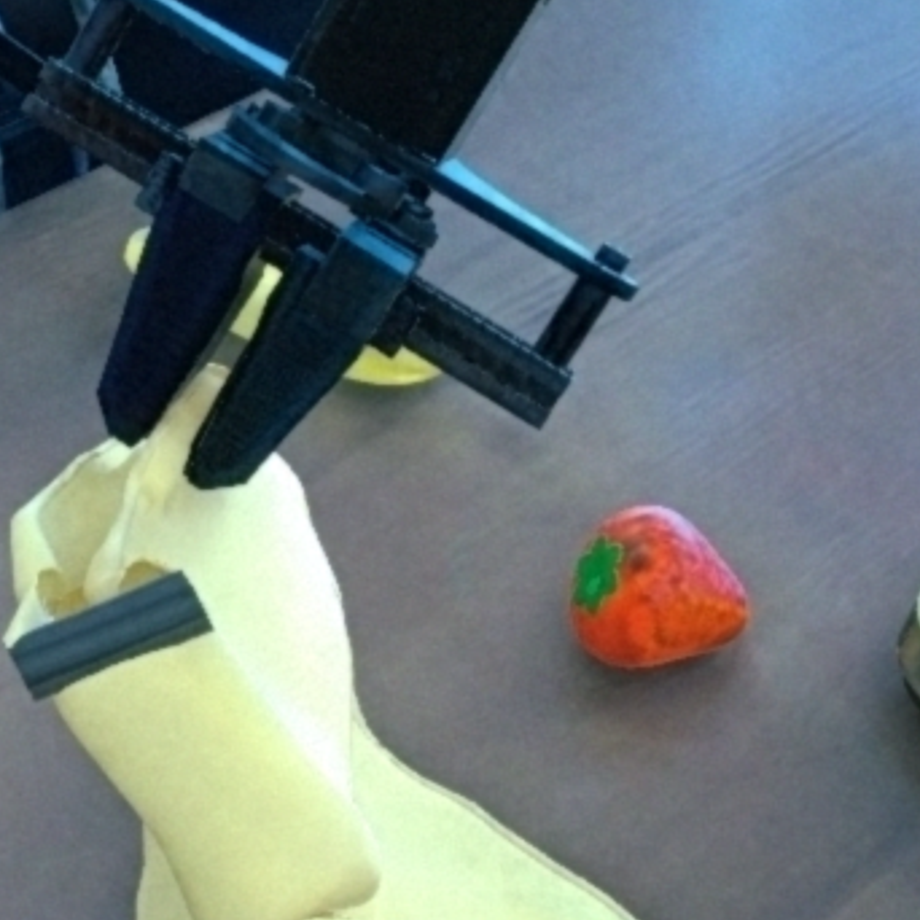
- Quick check: the red strawberry located at (630, 579) wider than 2 centimetres?
- yes
- What distance is the red strawberry located at (630, 579) from the camera at? I need it in cm.
- The z-distance from the camera to the red strawberry located at (630, 579) is 48.4 centimetres.
